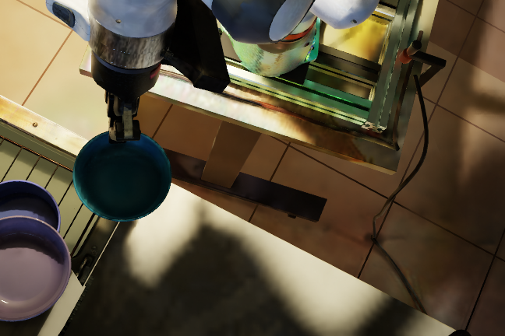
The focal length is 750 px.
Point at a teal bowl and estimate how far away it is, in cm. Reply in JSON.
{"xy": [112, 172], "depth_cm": 94.9}
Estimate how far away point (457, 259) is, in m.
2.261
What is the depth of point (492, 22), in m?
2.501
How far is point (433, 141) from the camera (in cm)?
234.4
